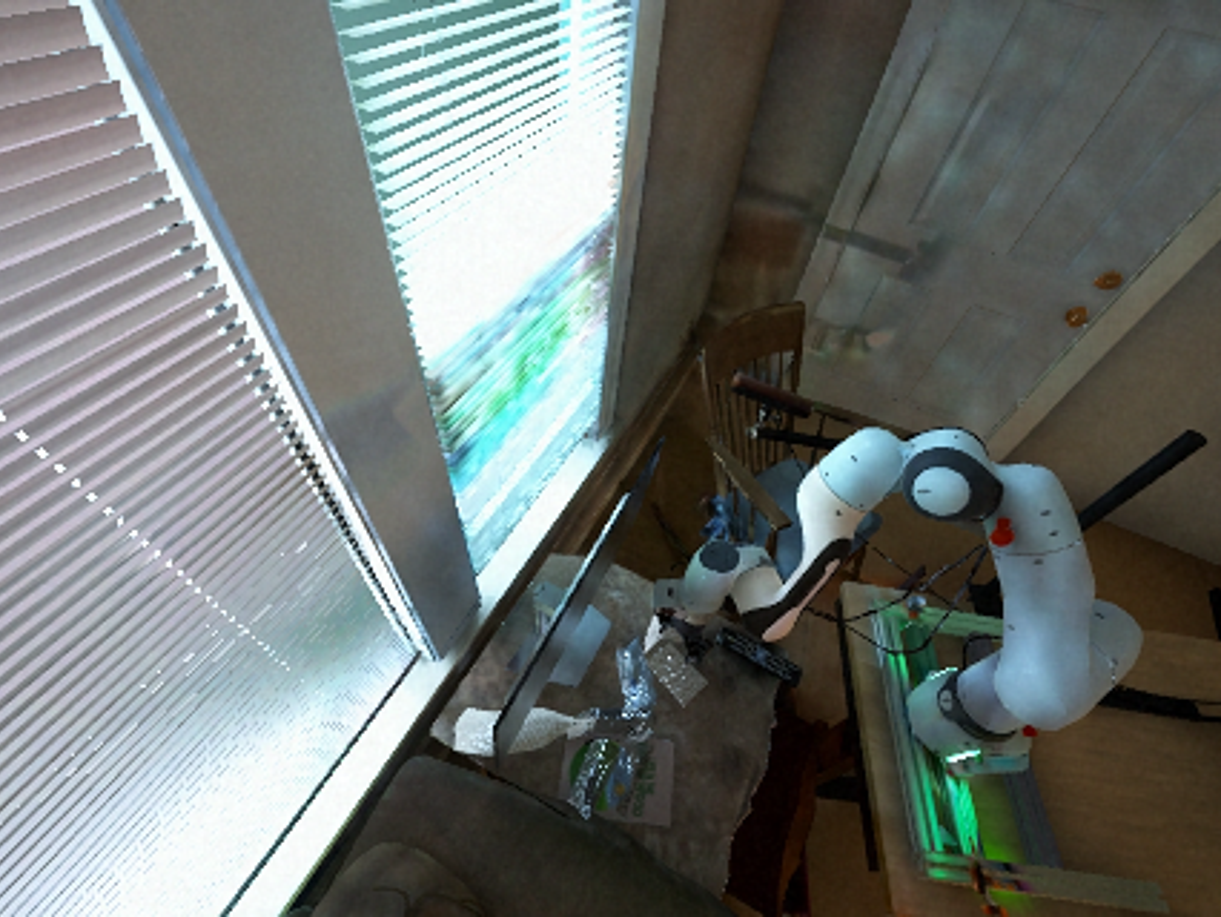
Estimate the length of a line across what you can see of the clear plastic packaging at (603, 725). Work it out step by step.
Physical size ≈ 17.9 cm
Edges: (573, 725), (659, 725)
Size in pixels = 659 − 573 = 86 px
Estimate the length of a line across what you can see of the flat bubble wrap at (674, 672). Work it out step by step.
Physical size ≈ 12.3 cm
Edges: (656, 655), (696, 694)
Size in pixels = √((696 − 656)² + (694 − 655)²) = 56 px
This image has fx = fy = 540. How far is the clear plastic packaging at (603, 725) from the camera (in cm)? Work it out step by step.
Distance = focal length × physical size / size in pixels = 540 × 17.9 / 86 = 112.4 cm
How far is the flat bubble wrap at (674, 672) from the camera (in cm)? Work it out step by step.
Distance = focal length × physical size / size in pixels = 540 × 12.3 / 56 = 118.6 cm
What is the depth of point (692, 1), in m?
1.10
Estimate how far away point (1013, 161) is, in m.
1.74
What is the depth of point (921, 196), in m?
1.91
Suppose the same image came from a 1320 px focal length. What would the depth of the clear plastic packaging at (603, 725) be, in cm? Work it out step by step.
Distance = focal length × physical size / size in pixels = 1320 × 17.9 / 86 = 274.7 cm
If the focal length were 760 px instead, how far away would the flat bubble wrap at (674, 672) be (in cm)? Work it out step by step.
Distance = focal length × physical size / size in pixels = 760 × 12.3 / 56 = 166.9 cm
